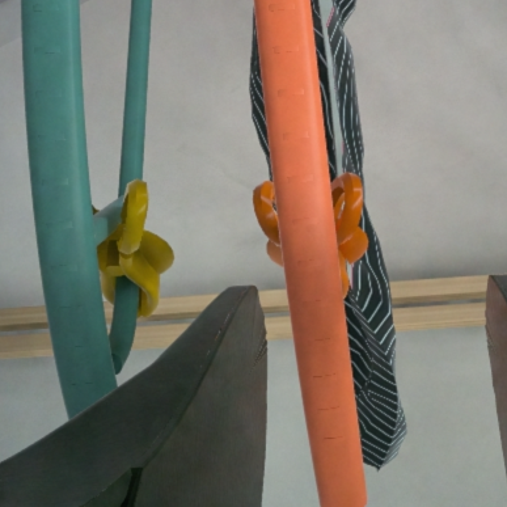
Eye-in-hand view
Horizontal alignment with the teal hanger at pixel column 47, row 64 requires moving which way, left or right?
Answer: left
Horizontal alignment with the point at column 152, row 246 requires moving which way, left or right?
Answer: left
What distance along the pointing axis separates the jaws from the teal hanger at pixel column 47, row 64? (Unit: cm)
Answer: 4.7
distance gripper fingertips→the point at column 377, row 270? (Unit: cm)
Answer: 11.7
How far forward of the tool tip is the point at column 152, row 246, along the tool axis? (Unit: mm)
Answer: 46
